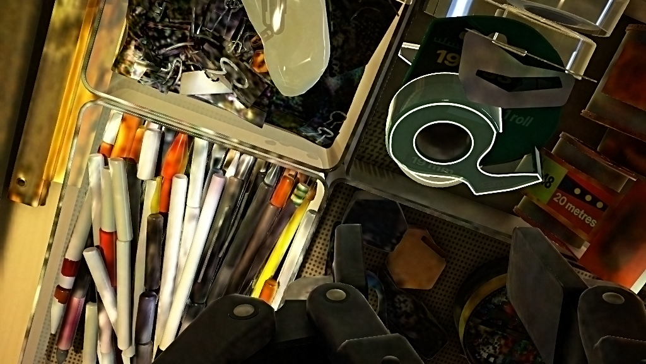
[INFO] the surface at 539,359 sideways correction: 4.6 in to the right
[INFO] side offset from the jaws to the surface at 645,0: 5.4 in to the right
[INFO] jaws-to-surface at 67,81 translation: 7.3 in to the left, 0.7 in up and 7.9 in forward
[INFO] the surface at 645,0 range from camera: 12.2 in
